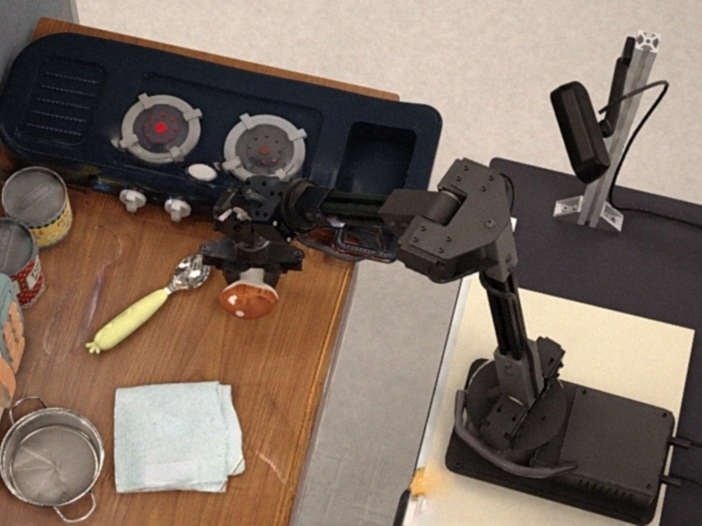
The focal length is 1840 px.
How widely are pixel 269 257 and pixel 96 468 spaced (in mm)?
267

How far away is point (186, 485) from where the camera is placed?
5.862 ft

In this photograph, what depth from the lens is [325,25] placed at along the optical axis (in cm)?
282.9

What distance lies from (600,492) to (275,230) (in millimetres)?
416

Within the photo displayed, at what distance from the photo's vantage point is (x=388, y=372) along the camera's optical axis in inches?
101.86

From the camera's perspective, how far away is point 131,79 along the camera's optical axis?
1937 millimetres

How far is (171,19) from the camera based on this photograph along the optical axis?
2823 millimetres

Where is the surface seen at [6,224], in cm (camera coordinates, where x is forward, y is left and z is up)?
(182.5, 34.2, 3.9)

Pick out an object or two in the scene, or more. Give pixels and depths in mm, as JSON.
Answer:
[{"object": "light blue napkin", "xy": [203, 456], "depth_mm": 1801}, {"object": "silver metal pot", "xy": [34, 458], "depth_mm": 1799}, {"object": "spoon", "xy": [137, 314], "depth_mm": 1852}]

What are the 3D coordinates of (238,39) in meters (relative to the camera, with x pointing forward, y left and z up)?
(2.812, 0.172, 0.341)

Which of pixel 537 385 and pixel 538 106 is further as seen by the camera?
pixel 538 106

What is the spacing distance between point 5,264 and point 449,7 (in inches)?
48.05

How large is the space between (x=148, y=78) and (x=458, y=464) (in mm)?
526

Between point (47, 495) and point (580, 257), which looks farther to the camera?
point (580, 257)

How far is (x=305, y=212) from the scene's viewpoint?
1.63m

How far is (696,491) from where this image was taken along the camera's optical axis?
1.82 m

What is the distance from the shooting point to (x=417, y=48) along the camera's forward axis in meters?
2.82

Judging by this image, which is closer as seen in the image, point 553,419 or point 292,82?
point 553,419
